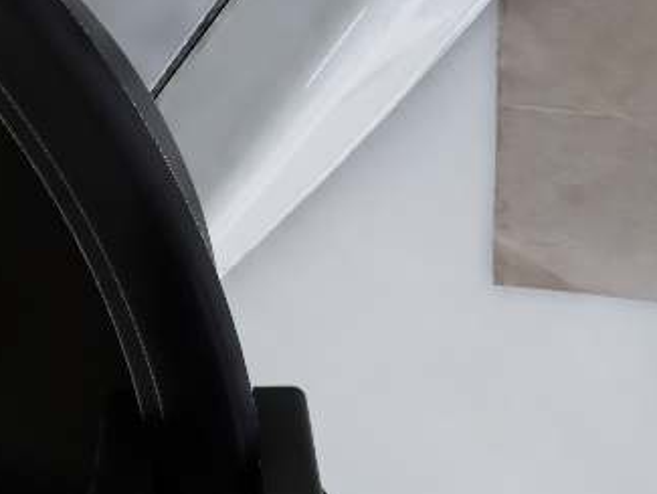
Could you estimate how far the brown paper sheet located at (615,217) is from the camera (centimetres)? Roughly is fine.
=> Approximately 62 centimetres.
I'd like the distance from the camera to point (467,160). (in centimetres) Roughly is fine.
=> Approximately 64 centimetres.
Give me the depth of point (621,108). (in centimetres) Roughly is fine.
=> Approximately 60 centimetres.
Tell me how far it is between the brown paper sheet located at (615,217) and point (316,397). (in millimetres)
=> Approximately 225 millimetres.
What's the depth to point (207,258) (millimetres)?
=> Approximately 122 millimetres.
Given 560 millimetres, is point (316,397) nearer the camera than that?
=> No.
